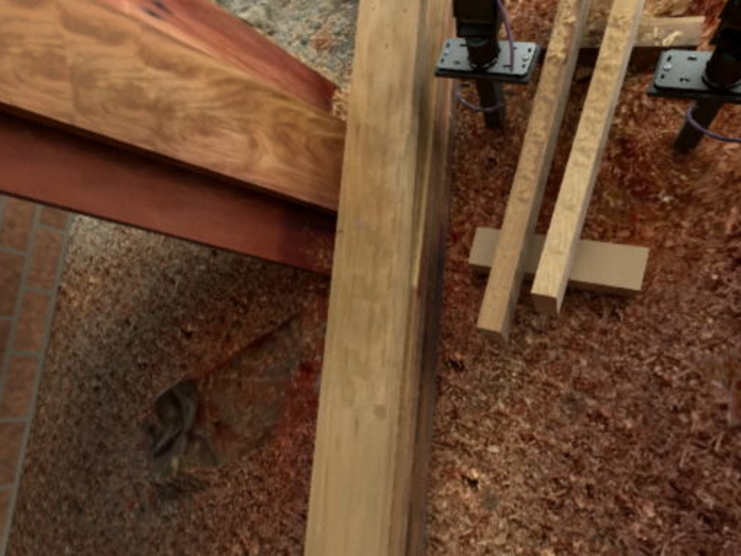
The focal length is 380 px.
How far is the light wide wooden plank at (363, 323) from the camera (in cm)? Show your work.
Actual size ~ 16.3 cm
Edge pixels: (327, 321), (403, 326)
Size in pixels = sqrt((403 - 327)**2 + (326 - 321)**2) = 76 px
Depth = focal length * actual size / size in pixels = 380 * 16.3 / 76 = 81.5 cm
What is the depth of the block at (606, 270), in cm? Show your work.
Actual size ~ 10.7 cm
Edge pixels: (603, 293), (611, 244)
Size in pixels = sqrt((611 - 603)**2 + (293 - 244)**2) = 50 px
Depth = focal length * actual size / size in pixels = 380 * 10.7 / 50 = 81.3 cm
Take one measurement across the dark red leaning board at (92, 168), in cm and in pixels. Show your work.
Actual size ~ 14.9 cm
Edge pixels: (79, 214), (101, 142)
Size in pixels = sqrt((101 - 79)**2 + (214 - 142)**2) = 75 px
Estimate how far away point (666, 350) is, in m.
0.761
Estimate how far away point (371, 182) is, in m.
0.823
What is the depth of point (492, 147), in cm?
99.4
